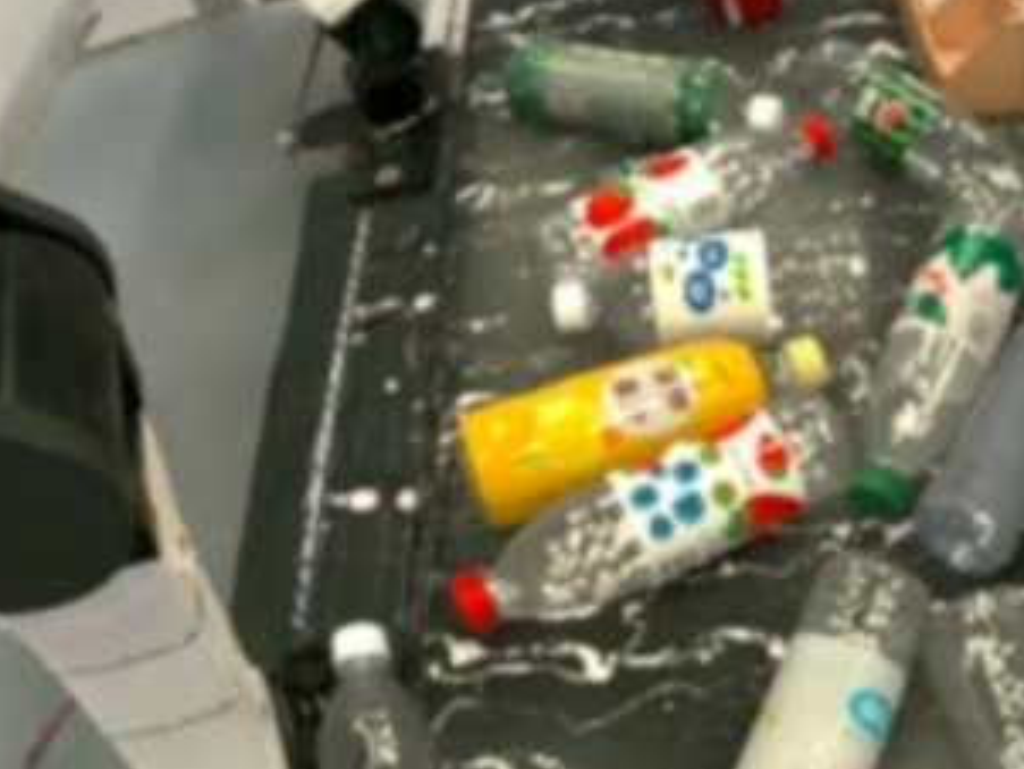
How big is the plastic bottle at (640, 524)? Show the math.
True size ≈ 21.4 cm
Endpoints: (483, 599), (843, 428)
Size in pixels = √((843 − 483)² + (599 − 428)²) = 399 px
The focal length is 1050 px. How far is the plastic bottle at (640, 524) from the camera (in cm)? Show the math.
Distance = focal length × true size ÷ size in pixels = 1050 × 21.4 ÷ 399 = 56.3 cm
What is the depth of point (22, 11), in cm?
15.0
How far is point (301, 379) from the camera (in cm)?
73.2
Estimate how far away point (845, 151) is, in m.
0.747
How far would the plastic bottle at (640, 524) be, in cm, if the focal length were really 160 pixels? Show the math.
Distance = focal length × true size ÷ size in pixels = 160 × 21.4 ÷ 399 = 8.6 cm
